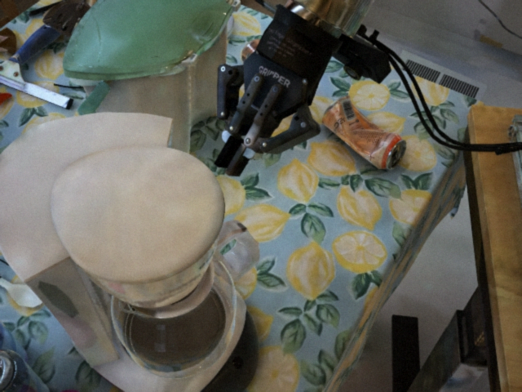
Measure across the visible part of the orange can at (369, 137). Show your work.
Real size ≈ 15.0 cm
Opposite edges: (329, 105), (400, 161)
Apparent size = sqrt((400 - 329)^2 + (161 - 105)^2) = 90 px
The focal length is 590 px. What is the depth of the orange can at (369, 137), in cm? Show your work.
Distance from the camera = focal length * real size / apparent size = 590 * 15.0 / 90 = 98.3 cm
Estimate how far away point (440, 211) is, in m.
1.160
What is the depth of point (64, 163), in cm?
58.0
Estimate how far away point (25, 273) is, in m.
0.509
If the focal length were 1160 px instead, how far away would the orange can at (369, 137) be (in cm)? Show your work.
Distance from the camera = focal length * real size / apparent size = 1160 * 15.0 / 90 = 193.3 cm
